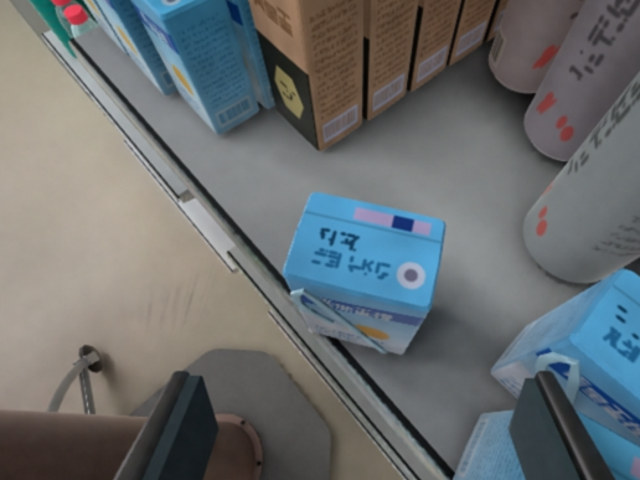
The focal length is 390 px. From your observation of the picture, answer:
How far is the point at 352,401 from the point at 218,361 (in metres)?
0.589

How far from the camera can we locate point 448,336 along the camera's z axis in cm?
20.2

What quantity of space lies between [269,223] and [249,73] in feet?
0.329

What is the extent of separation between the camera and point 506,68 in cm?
25.5

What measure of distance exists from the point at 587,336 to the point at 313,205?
0.099m

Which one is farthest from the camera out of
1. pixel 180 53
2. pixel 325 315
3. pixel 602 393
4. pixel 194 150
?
pixel 194 150

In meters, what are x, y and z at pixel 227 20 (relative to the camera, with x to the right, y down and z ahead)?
(-0.048, -0.118, 0.217)

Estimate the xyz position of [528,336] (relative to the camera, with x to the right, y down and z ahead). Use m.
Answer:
(0.094, 0.043, 0.168)

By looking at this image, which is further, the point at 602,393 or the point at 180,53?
the point at 180,53

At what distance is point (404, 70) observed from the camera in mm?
252

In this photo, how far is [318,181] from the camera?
25.1 cm

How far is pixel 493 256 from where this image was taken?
21.9 cm

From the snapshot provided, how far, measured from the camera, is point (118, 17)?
0.240 metres

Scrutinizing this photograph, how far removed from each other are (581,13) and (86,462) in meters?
0.516

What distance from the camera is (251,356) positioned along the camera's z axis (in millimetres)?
1063

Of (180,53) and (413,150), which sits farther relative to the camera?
(413,150)

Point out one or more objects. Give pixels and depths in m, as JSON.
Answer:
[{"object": "tan drink carton", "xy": [433, 52], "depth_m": 0.257}, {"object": "small blue drink carton", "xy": [393, 268], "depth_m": 0.130}]

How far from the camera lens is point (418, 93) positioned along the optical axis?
0.277m
